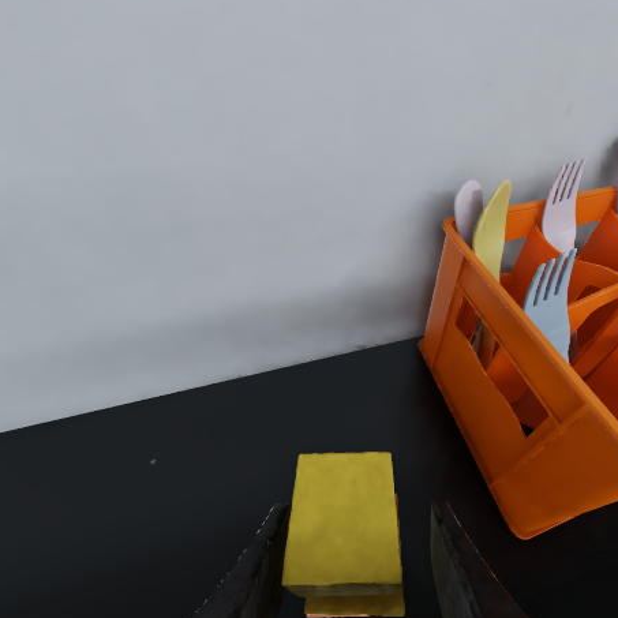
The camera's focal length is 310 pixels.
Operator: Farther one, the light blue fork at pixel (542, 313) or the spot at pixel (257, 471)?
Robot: the spot at pixel (257, 471)
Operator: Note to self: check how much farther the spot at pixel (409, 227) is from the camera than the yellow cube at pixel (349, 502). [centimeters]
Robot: 6.2 cm
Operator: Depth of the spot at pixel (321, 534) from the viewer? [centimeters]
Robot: 10.9 cm
